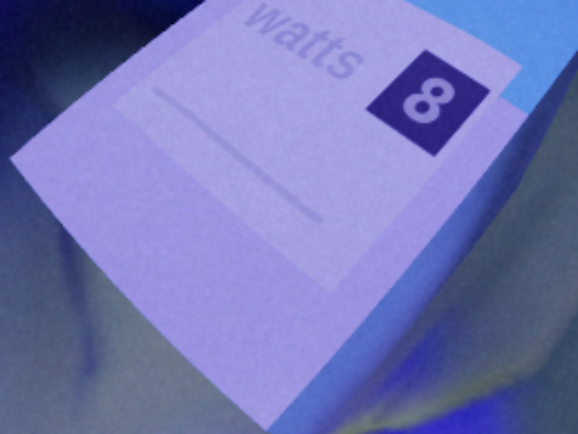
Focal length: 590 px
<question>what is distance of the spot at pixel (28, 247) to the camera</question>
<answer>22 cm</answer>
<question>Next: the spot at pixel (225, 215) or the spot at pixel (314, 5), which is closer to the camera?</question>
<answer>the spot at pixel (225, 215)</answer>
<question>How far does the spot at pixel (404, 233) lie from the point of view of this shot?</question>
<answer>11 cm</answer>
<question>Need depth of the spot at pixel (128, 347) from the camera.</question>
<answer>21 cm</answer>
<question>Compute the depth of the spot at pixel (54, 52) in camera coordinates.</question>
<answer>22 cm</answer>
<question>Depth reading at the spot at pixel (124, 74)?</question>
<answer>13 cm</answer>
